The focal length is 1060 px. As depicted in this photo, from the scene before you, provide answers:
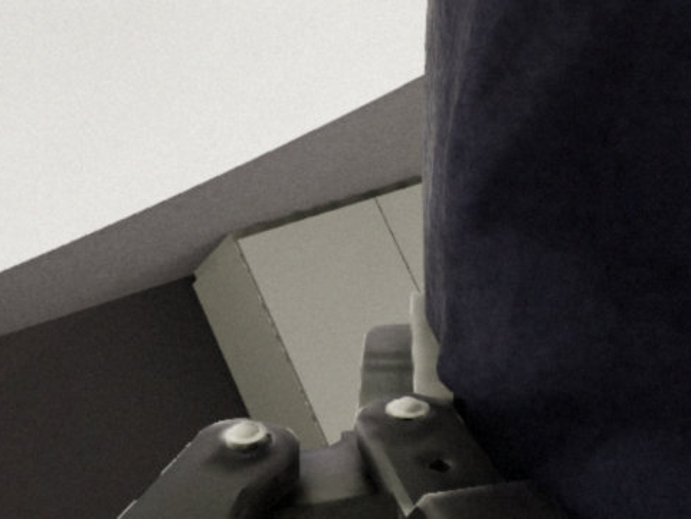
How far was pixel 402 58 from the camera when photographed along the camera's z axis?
1.188 feet

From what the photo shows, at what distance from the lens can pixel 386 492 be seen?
0.109 metres

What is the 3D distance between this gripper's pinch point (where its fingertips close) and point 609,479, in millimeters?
47

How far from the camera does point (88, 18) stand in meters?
0.240

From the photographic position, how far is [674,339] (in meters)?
0.121

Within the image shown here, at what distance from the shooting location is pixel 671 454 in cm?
11.9

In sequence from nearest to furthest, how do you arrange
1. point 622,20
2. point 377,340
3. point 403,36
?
point 622,20
point 377,340
point 403,36

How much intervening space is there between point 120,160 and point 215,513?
246 millimetres

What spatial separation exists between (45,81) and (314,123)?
14.1 centimetres

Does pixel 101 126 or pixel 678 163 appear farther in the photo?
pixel 101 126

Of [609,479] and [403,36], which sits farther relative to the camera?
[403,36]

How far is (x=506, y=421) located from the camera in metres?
0.125

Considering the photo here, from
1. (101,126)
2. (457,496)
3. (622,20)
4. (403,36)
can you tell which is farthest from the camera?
(403,36)

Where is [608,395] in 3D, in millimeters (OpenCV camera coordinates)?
(30, 15, 120)

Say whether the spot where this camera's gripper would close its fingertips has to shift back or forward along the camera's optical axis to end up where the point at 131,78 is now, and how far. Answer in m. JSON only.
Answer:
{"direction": "forward", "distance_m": 0.113}

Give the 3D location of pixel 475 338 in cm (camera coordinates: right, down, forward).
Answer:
(1.6, 1.0, 13.1)

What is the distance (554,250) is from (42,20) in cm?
14.9

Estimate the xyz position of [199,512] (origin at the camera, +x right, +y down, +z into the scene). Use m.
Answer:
(-0.014, 0.025, 0.104)

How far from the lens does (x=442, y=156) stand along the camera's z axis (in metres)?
0.138

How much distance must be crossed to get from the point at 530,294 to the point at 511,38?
1.20 inches

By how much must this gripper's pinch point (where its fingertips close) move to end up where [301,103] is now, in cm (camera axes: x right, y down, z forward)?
(-5.3, -6.7, 19.2)

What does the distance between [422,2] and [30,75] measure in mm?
124

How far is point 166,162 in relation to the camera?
0.356m

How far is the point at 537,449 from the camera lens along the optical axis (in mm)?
125

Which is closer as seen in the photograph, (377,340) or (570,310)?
(570,310)
